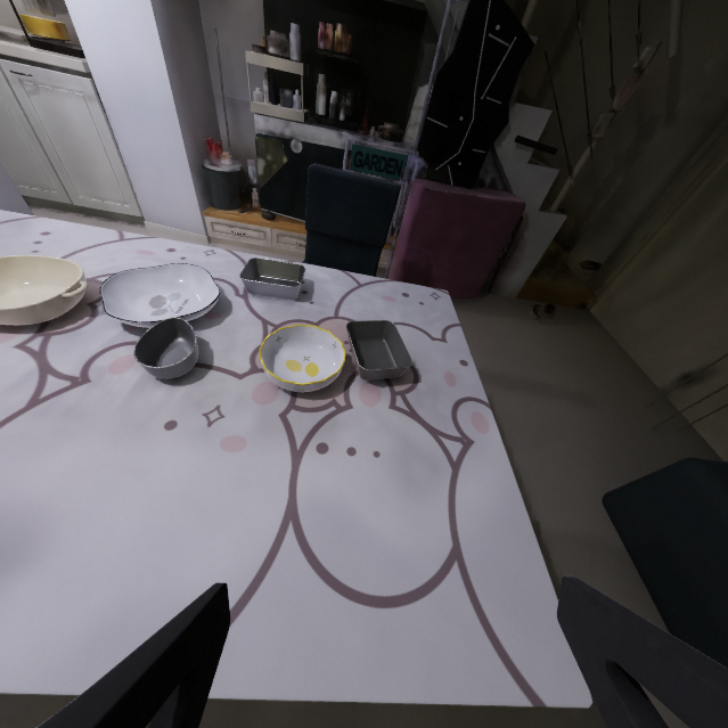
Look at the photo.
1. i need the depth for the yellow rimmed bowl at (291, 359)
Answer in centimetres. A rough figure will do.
Looks like 51 centimetres.
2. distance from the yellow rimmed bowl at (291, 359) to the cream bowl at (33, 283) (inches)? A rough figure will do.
About 20 inches apart.
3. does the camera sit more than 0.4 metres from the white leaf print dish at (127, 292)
yes
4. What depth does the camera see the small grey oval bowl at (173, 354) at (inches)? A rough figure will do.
It's 19 inches away.
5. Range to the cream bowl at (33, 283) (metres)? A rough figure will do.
It's about 0.53 metres away.
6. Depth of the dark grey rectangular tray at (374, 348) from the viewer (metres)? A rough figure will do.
About 0.58 metres.
